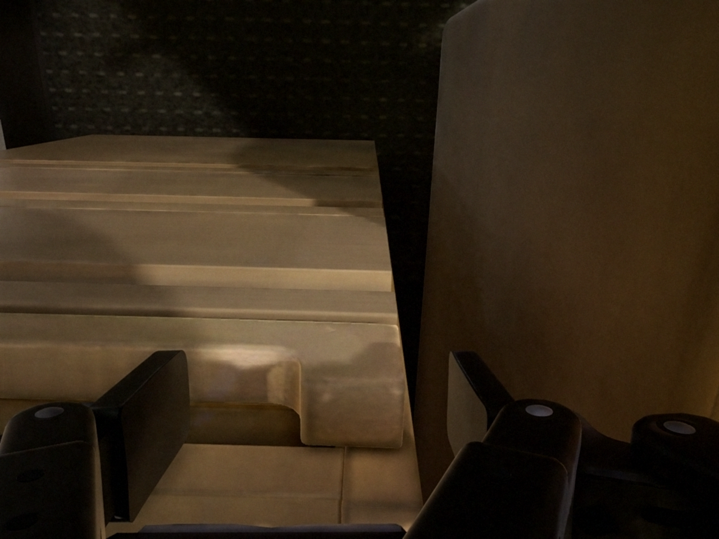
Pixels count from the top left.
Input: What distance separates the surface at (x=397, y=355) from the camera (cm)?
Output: 14.9 cm
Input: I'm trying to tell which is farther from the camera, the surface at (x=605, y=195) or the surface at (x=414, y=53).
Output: The surface at (x=414, y=53)
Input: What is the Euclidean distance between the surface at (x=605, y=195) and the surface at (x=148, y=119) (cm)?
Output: 73.6 cm
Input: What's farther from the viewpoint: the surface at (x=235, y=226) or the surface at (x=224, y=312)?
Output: The surface at (x=235, y=226)
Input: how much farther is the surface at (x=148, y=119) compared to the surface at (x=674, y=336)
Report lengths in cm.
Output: 63.0 cm
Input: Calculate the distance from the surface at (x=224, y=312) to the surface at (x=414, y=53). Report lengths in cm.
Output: 67.6 cm
